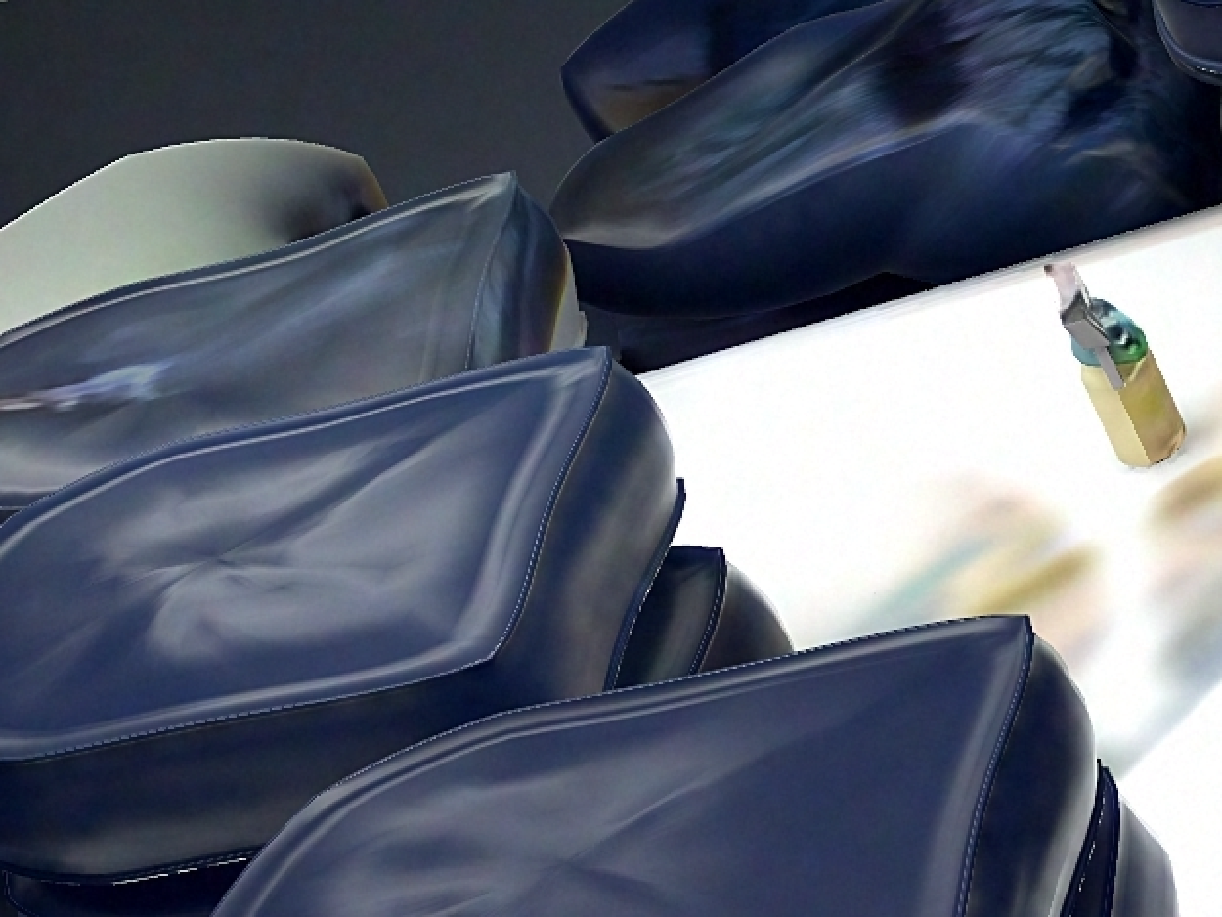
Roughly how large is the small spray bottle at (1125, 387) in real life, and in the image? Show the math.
Physical span ≈ 14.4 cm
Edges: (1069, 262), (1159, 461)
Span in pixels = √((1159 - 1069)² + (461 - 262)²) = 218 px
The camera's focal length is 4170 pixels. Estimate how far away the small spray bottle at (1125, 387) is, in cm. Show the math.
Distance = focal length × physical span / span in pixels = 4170 × 14.4 / 218 = 275.4 cm
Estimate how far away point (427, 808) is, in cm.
221.5
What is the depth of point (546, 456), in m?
2.449
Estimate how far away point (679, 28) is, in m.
3.534
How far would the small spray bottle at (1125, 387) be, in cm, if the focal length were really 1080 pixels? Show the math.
Distance = focal length × physical span / span in pixels = 1080 × 14.4 / 218 = 71.3 cm
